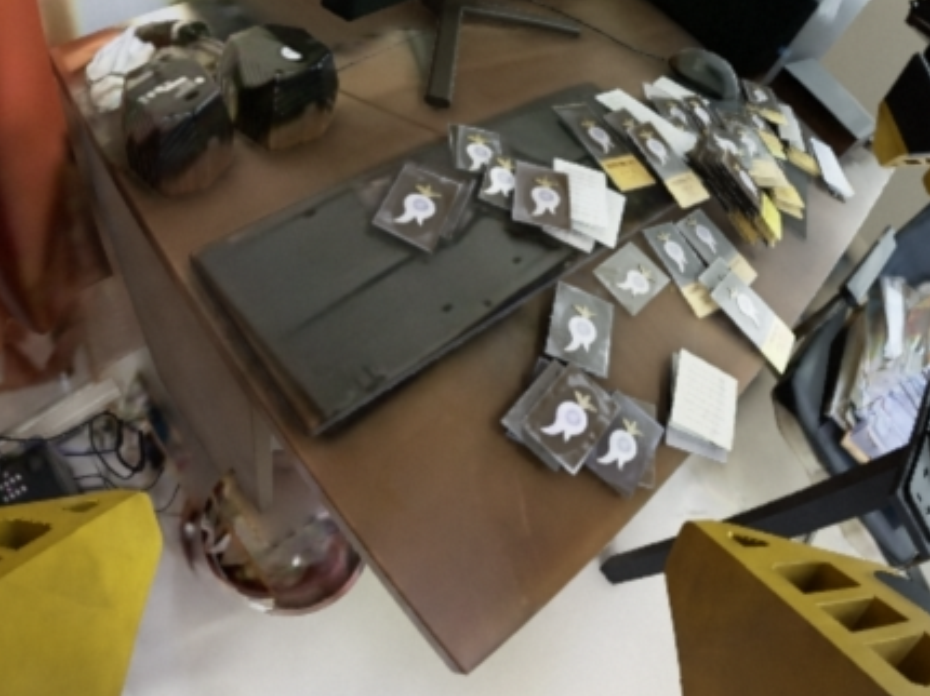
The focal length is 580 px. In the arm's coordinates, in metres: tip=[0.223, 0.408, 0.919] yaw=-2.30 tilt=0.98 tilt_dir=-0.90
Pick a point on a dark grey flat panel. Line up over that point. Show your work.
Dark grey flat panel: at (364, 299)
Going straight down, the gripper lands at: (288, 620)
Gap right in the image ≈ 0.003 m
Gap up in the image ≈ 0.160 m
Image right, in the arm's axes = (cos(yaw), sin(yaw)) = (cos(-2.30), sin(-2.30)) = (-0.666, -0.746)
Image up, in the arm's axes = (-sin(yaw), cos(yaw)) = (0.746, -0.666)
Move = gap right × image right + gap up × image up = 0.003 × (-0.666, -0.746) + 0.160 × (0.746, -0.666) = (0.117, -0.109) m
New position = tip + move = (0.223, 0.408) + (0.117, -0.109) = (0.340, 0.299) m
Distance to move = √(0.117² + (-0.109)²) = 0.160 m
Already lined up (within 0.02 m)? 0.160 ≥ 0.02, so no
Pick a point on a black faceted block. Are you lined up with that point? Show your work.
Black faceted block: at (258, 61)
Going straight down, the gripper lands at: (288, 620)
Gap right in the image ≈ -0.088 m
Gap up in the image ≈ 0.301 m
Image right, in the arm's axes = (cos(yaw), sin(yaw)) = (cos(-2.30), sin(-2.30)) = (-0.666, -0.746)
Image up, in the arm's axes = (-sin(yaw), cos(yaw)) = (0.746, -0.666)
Move = gap right × image right + gap up × image up = -0.088 × (-0.666, -0.746) + 0.301 × (0.746, -0.666) = (0.283, -0.135) m
New position = tip + move = (0.223, 0.408) + (0.283, -0.135) = (0.506, 0.273) m
Distance to move = √(0.283² + (-0.135)²) = 0.314 m
Lined up (within 0.02 m)? 0.314 ≥ 0.02, so no
